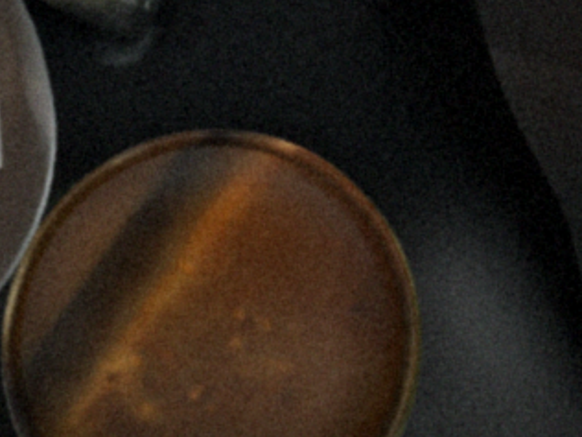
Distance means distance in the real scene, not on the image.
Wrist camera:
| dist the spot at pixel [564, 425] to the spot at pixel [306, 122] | 0.08 m |
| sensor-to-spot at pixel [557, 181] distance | 0.11 m |
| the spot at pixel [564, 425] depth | 0.15 m |
